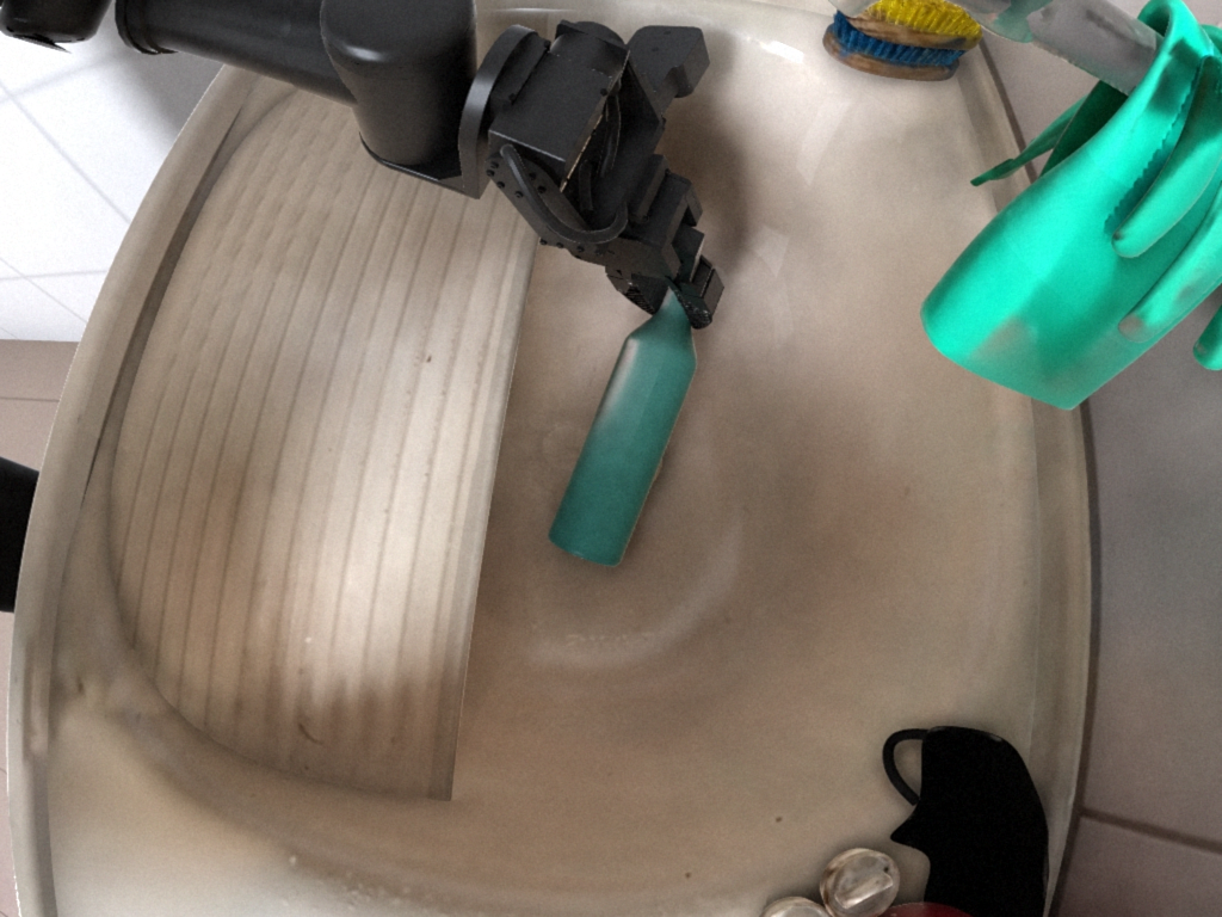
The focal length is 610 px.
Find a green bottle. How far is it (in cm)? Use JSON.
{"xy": [642, 387], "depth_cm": 46.5}
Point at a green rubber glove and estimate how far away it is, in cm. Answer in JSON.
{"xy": [1202, 127], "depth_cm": 8.9}
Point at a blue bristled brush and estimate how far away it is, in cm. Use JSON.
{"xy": [919, 62], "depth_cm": 35.4}
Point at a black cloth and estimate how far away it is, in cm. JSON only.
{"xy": [975, 786], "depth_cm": 23.3}
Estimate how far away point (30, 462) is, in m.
1.230
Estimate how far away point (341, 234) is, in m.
0.366
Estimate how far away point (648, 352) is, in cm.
46.6
